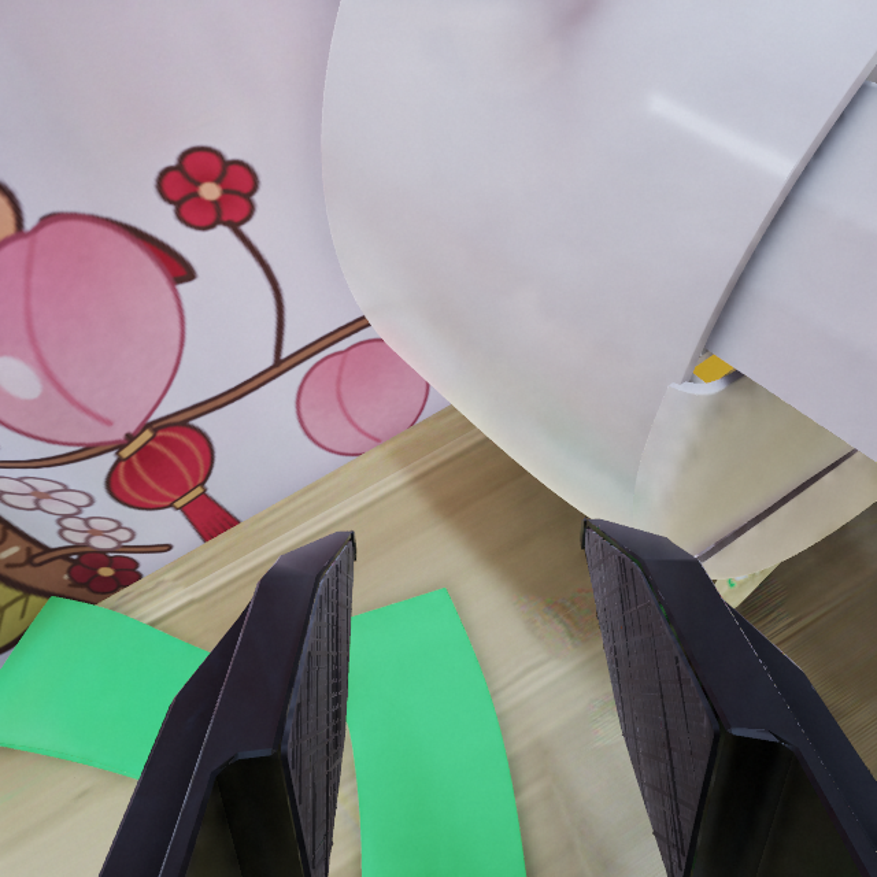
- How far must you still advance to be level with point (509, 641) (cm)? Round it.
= 12
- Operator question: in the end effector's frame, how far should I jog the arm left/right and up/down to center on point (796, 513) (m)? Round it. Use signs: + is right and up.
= [+0.11, -0.05]
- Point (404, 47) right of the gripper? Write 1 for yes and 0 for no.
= 0
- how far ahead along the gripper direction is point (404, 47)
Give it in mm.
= 100
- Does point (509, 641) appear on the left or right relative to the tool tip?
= right
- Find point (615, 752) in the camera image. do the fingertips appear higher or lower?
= higher
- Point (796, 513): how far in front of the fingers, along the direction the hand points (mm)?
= 81
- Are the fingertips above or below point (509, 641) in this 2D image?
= above
